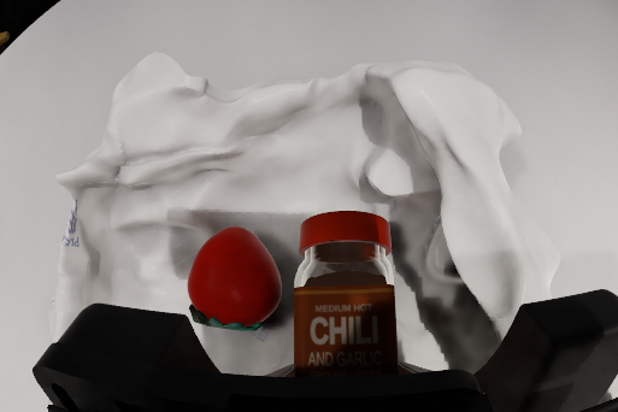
From this vantage point, how far off is the red strawberry toy in cm? A rough figure will do. Say it as you would aloud.
fifteen centimetres
Up or down relative to the camera picture to get the arm pointing at the red strawberry toy?
up
In this wrist-cam shot, is the red strawberry toy on the left or the right side of the fingers?
left
